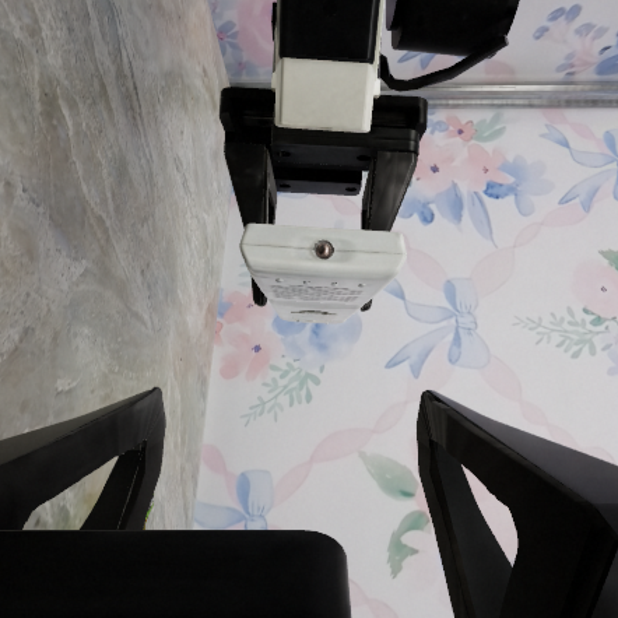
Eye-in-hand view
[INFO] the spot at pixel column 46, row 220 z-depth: 10.4 inches.
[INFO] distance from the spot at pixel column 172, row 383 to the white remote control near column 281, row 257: 14.9 inches.
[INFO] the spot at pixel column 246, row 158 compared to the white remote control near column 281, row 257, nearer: The white remote control near column 281, row 257.
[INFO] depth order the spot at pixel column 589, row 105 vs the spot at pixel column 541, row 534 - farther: The spot at pixel column 589, row 105.
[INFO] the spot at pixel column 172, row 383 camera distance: 18.5 inches.
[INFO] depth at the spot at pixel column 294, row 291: 6.3 inches.
